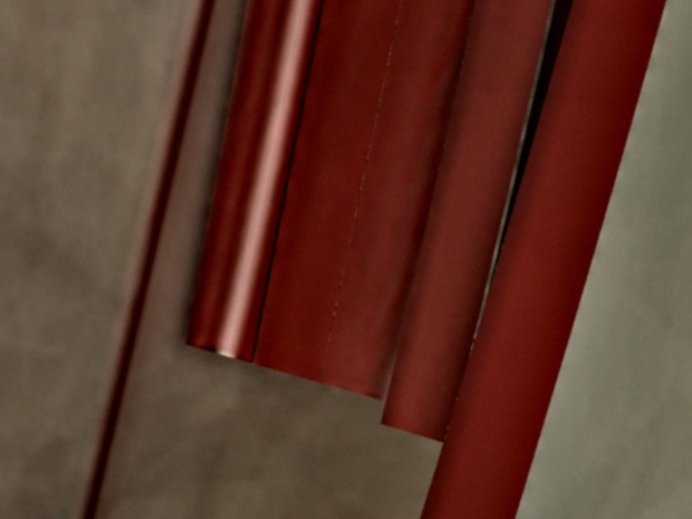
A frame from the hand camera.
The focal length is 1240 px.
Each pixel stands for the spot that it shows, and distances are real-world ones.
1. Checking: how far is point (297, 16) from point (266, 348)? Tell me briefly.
roughly 0.035m
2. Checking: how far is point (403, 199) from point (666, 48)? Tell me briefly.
roughly 0.034m
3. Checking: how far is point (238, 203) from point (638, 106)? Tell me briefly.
roughly 0.049m
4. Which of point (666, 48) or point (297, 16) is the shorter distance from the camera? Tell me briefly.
Looks like point (666, 48).
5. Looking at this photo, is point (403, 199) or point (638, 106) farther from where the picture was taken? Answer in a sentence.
Point (403, 199) lies farther out.
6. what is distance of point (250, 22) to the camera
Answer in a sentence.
The camera is 0.134m from point (250, 22).
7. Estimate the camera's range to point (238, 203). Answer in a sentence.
I'd say 0.135m.
